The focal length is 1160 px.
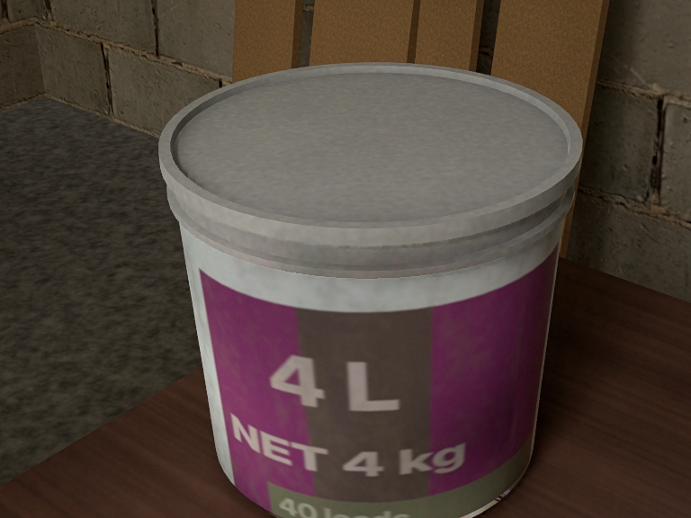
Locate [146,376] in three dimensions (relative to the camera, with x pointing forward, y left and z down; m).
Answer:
(1.859, 0.321, 0.189)

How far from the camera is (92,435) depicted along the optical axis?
70.6 cm

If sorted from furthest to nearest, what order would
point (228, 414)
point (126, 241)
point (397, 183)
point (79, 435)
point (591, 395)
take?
point (126, 241)
point (79, 435)
point (591, 395)
point (228, 414)
point (397, 183)

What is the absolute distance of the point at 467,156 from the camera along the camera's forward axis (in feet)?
1.918

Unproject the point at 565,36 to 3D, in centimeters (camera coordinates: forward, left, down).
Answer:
(159.7, -30.4, -30.8)

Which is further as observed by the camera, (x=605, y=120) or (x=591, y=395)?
(x=605, y=120)

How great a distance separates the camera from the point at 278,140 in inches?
23.95

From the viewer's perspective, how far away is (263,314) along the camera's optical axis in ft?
1.833

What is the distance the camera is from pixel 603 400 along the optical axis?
725 millimetres

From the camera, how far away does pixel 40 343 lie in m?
1.953

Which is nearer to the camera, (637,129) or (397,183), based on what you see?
(397,183)

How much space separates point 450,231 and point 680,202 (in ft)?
4.650

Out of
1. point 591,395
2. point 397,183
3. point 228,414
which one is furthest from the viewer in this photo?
point 591,395

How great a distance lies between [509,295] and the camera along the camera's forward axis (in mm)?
563

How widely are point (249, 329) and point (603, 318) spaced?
0.330 metres

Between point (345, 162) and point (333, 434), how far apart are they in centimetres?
13.7

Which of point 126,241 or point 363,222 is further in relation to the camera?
point 126,241

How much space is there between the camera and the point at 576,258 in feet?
6.654

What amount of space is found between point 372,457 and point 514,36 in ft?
3.825

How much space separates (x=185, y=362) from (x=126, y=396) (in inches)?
4.79

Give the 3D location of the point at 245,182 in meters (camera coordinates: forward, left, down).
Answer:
(0.564, 0.049, -0.038)

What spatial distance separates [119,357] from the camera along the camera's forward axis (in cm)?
190.9

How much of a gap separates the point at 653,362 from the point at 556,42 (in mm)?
930
